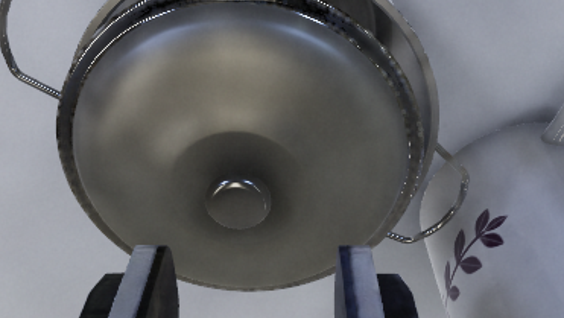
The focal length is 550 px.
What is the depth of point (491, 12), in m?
0.191
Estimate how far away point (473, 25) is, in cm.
19.4
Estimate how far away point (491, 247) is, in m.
0.181
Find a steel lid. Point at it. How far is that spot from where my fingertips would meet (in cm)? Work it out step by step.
Where the fingertips would meet: at (254, 273), depth ~ 11.9 cm
Steel lid: at (152, 149), depth ~ 13.3 cm
Forward = object depth - fingertip depth = 13.3 - 11.9 = 1.4 cm
Right of the fingertips ~ -2.5 cm
Down from the fingertips ~ -2.8 cm
Distance = sqrt(forward**2 + right**2 + down**2) = sqrt(1.4**2 + (-2.5)**2 + (-2.8)**2) = 4.0 cm
